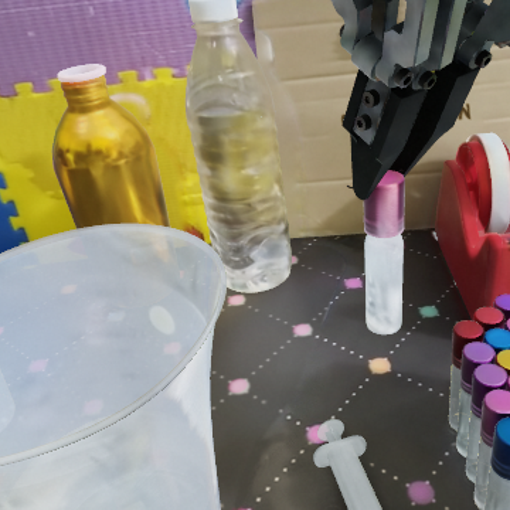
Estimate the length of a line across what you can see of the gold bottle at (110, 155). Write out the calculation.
Real span ≈ 7.4 cm
Endpoints: (53, 167), (154, 147)
Span in pixels = √((154 - 53)² + (167 - 147)²) = 103 px
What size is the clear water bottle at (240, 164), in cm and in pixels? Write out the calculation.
Real span ≈ 20.9 cm
Endpoints: (212, 22), (265, 290)
Span in pixels = √((265 - 212)² + (290 - 22)²) = 273 px
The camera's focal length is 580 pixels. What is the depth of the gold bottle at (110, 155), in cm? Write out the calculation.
Depth = focal length · real span / span in pixels = 580 · 7.4 / 103 = 41.7 cm
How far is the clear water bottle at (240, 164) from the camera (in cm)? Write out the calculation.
Depth = focal length · real span / span in pixels = 580 · 20.9 / 273 = 44.4 cm
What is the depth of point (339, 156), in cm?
53.0
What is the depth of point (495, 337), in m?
0.305
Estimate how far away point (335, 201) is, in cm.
54.7
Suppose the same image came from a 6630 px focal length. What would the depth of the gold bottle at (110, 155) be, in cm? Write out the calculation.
Depth = focal length · real span / span in pixels = 6630 · 7.4 / 103 = 476.3 cm
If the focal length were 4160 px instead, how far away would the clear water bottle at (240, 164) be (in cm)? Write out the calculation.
Depth = focal length · real span / span in pixels = 4160 · 20.9 / 273 = 318.5 cm
